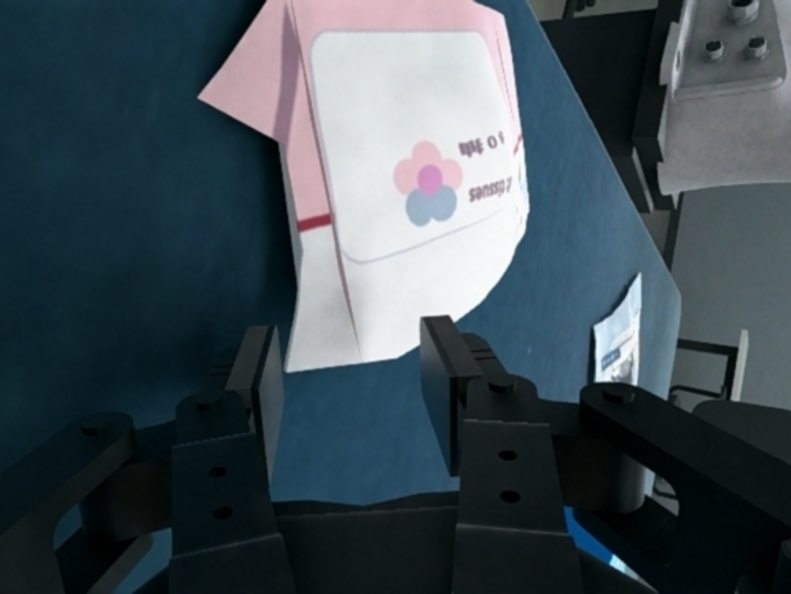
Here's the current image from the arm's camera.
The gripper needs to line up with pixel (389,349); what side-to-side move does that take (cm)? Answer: Right by 1.2 cm.
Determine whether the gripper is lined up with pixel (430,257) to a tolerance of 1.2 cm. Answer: No.
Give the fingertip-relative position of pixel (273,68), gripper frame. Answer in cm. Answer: Left by 1.8 cm, up by 6.8 cm, forward by 2.1 cm.
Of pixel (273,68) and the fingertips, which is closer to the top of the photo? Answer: Pixel (273,68).
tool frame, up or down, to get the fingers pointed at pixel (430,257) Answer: Up.
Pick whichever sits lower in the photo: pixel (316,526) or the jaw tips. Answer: Pixel (316,526).
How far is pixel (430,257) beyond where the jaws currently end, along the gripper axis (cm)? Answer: 4.6 cm.
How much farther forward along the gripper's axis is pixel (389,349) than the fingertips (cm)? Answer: 2.9 cm.
